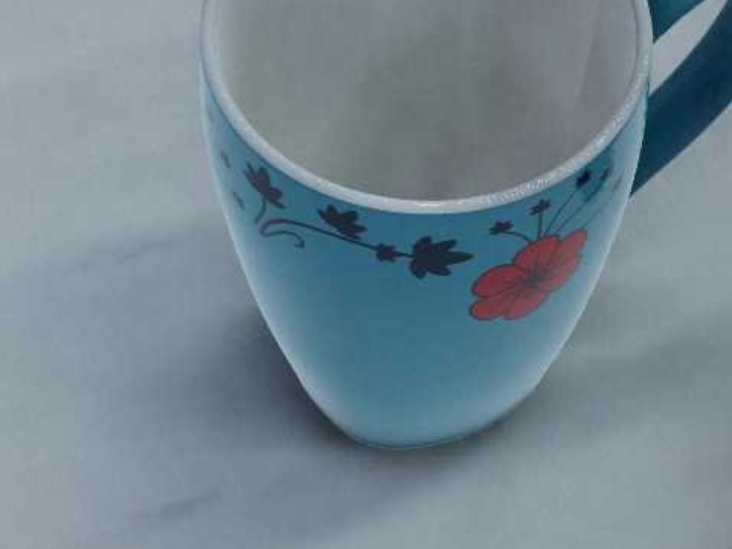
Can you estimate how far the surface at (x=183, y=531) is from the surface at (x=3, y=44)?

It's about 0.134 meters.

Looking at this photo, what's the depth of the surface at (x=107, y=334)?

It's about 0.614 meters away.

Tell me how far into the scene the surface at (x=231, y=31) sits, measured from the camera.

The surface at (x=231, y=31) sits about 0.545 meters away.

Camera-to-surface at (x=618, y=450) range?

The depth is 0.598 meters.

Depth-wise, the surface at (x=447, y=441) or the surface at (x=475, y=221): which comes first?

Going with the surface at (x=475, y=221).

